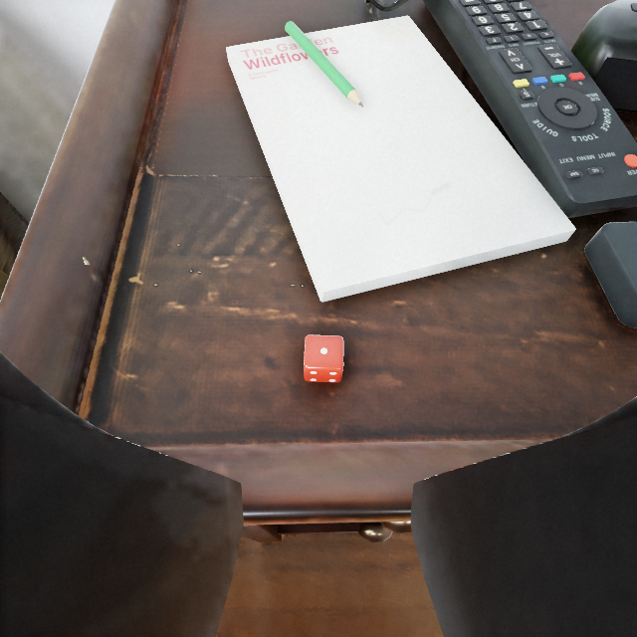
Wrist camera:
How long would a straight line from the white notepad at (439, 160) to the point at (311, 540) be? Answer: about 698 millimeters
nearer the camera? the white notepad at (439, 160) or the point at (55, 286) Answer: the point at (55, 286)
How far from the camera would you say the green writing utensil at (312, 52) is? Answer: about 260 millimeters
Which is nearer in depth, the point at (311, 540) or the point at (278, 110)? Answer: the point at (278, 110)
